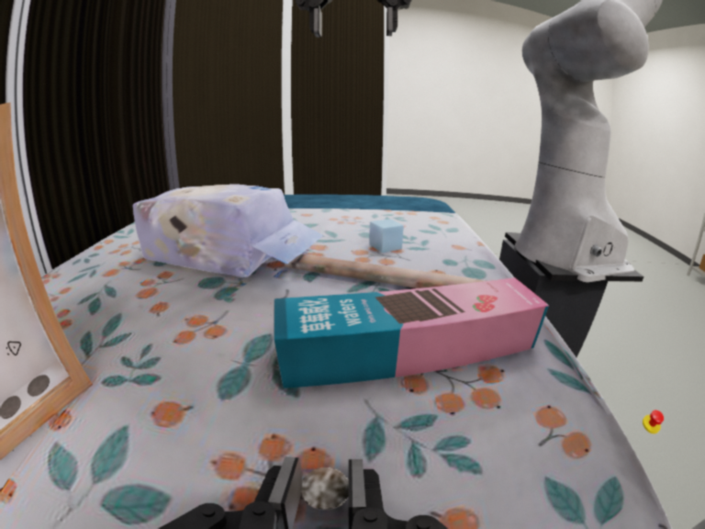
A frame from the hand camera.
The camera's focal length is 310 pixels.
- Fingertips to the purple tissue pack at (221, 227): how far (centimeters)? Digits only.
= 29.0
- Measured only along the gripper's pointing direction, how far away from the fingertips is the light blue cube block at (388, 240) (centimeters)? Digits only.
= 29.7
- How should I move — left/right, up/down — so the gripper aims at the light blue cube block at (388, 240) (centimeters)? Digits only. Count right and down as positive.
= (6.3, -13.8)
